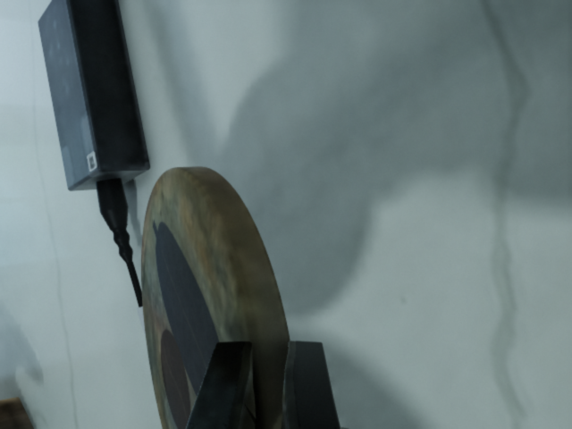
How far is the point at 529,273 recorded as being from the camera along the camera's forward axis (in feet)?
0.463

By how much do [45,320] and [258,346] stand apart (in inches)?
16.39

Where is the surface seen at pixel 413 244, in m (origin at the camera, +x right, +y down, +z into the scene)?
(0.043, 0.010, 0.167)

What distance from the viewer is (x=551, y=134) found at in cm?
13.3

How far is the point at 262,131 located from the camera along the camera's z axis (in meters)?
0.215

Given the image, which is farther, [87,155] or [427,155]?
[87,155]

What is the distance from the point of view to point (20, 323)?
50.2cm

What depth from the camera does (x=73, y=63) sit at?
27.3 cm

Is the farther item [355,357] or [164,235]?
[355,357]

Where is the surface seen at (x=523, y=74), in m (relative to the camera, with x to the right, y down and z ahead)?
(0.065, -0.039, 0.137)

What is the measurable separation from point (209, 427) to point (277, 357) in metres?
0.028

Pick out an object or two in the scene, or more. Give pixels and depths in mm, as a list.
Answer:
- black power adapter (85, 114): 268 mm

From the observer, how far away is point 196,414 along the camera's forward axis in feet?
0.236

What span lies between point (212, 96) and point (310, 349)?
0.568 ft

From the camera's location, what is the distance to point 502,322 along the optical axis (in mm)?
148

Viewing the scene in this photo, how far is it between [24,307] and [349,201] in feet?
1.380

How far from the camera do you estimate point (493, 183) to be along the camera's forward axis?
14.6cm

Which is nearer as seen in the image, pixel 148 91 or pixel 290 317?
pixel 290 317
